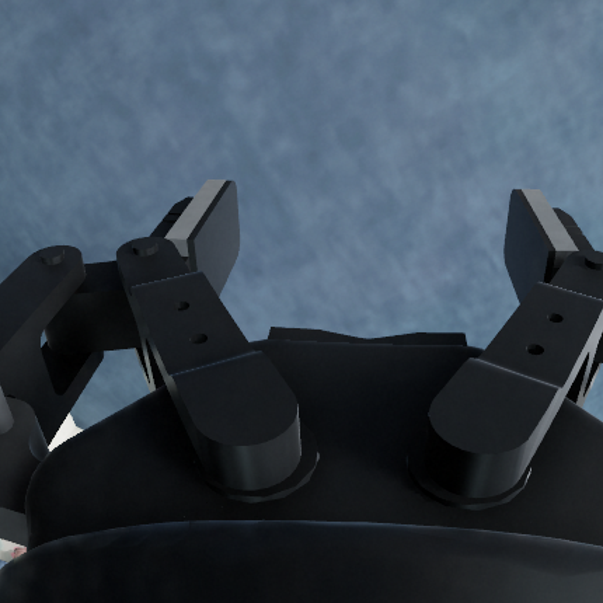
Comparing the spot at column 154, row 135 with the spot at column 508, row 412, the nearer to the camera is the spot at column 508, row 412.
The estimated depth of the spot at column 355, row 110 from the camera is 226 mm.
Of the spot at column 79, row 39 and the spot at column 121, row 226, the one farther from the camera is the spot at column 121, row 226.
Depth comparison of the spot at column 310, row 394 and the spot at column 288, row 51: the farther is the spot at column 288, row 51.
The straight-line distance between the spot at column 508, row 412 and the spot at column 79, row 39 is 234 mm.
